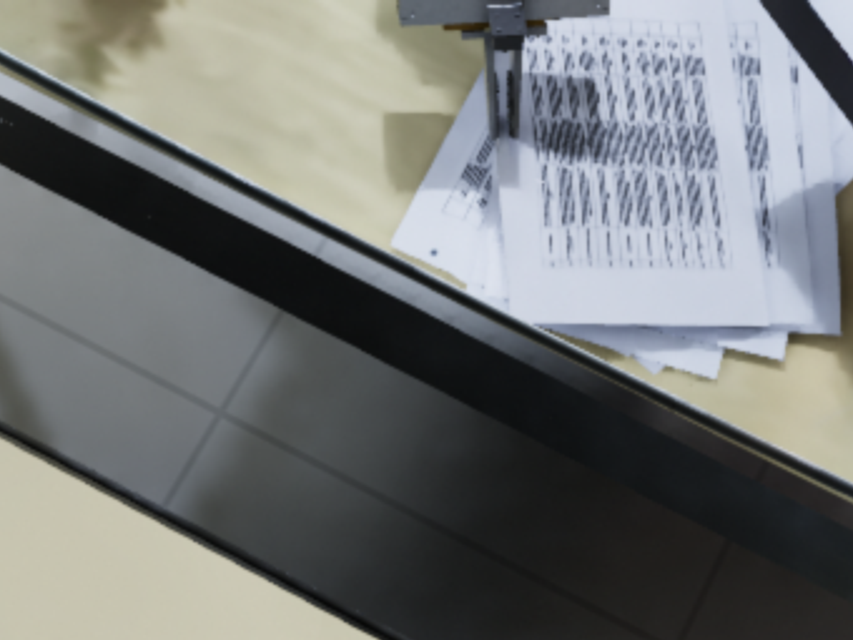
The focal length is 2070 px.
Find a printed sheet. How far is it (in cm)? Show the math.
Pixel: (789, 304)
Edges: (748, 166), (797, 159)
Apparent size = √((797 - 748)² + (166 - 159)²) = 49 px
Real size ≈ 4.3 cm
Depth = focal length × real size / apparent size = 2070 × 4.3 / 49 = 181.7 cm
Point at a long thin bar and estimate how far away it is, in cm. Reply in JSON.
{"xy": [688, 407], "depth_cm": 148.2}
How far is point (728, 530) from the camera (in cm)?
147.5
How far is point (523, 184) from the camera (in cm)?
168.8
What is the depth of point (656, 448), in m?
1.495
